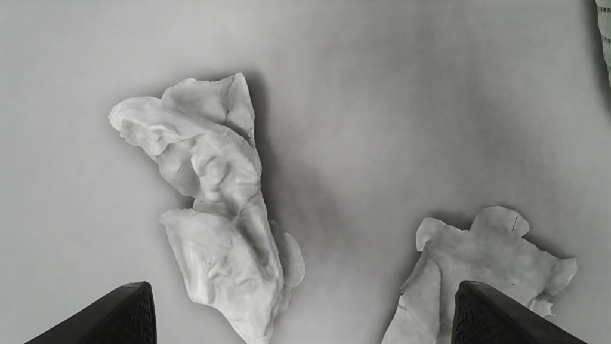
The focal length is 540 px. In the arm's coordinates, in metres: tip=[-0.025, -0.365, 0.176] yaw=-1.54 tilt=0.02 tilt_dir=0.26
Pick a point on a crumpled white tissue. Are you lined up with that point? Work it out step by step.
Crumpled white tissue: pixel (215, 141)
Where the gripper would land: (306, 195)
Error right in the image ≈ -0.028 m
Error up in the image ≈ 0.028 m
Image right, in the arm's axes = (cos(yaw), sin(yaw)) = (cos(-1.54), sin(-1.54)) = (0.031, -1.000)
Image up, in the arm's axes = (-sin(yaw), cos(yaw)) = (1.000, 0.031)
Move = error right · image right + error up · image up = -0.028 · (0.031, -1.000) + 0.028 · (1.000, 0.031) = (0.027, 0.029) m
Goal = tip + move = (-0.025, -0.365) + (0.027, 0.029) = (0.002, -0.336) m
Distance to move = √(0.027² + 0.029²) = 0.040 m
Lined up (within 0.02 m)? 0.040 ≥ 0.02, so no
